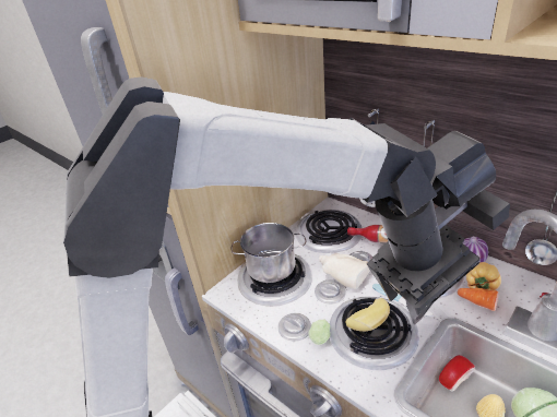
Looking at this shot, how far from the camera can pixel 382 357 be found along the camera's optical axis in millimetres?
592

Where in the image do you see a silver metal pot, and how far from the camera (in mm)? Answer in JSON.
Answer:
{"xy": [259, 241], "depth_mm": 767}

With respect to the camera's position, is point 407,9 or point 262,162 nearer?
point 262,162

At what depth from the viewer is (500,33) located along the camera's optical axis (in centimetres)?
39.1

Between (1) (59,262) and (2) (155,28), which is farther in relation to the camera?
(1) (59,262)

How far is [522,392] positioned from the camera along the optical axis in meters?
0.555

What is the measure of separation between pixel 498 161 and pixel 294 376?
0.469 m

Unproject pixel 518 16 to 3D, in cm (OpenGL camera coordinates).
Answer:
(22.8, 18.3, -39.9)

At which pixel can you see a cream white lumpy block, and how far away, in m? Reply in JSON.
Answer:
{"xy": [339, 269], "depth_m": 0.708}

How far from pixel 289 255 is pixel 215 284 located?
15.6cm

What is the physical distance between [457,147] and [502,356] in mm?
362

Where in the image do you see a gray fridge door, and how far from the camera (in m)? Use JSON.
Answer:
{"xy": [175, 302], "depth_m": 0.773}

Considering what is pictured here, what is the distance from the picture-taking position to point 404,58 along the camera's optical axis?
2.218ft

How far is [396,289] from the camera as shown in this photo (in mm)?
500

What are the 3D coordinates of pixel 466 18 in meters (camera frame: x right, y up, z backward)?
(0.182, 0.185, -0.405)

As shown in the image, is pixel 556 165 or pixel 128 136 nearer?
pixel 128 136

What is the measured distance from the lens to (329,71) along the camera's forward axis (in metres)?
0.786

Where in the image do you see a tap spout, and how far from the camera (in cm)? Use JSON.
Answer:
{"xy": [545, 215], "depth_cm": 53.2}

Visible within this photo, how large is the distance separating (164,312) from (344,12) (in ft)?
2.479

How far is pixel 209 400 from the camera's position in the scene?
1.089 m

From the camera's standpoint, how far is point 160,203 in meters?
0.277
